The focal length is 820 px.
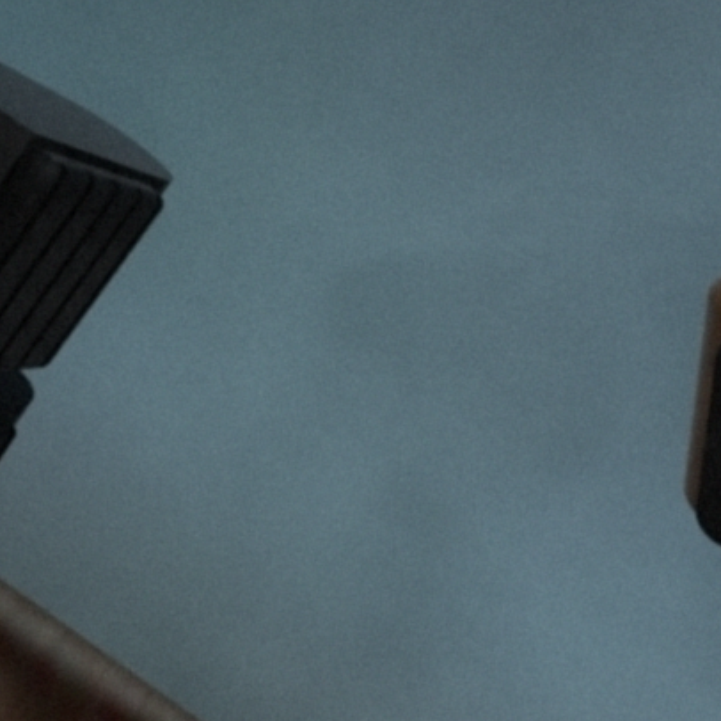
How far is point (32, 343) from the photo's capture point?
0.255 feet

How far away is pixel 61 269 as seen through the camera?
0.238ft

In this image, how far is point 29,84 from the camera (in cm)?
7.5

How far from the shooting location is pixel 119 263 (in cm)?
7.9

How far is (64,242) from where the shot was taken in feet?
0.228

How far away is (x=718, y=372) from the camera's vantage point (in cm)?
7.1

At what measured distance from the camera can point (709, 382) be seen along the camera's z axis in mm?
77

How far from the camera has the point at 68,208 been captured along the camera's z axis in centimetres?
6.7

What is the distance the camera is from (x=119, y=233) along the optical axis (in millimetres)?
75
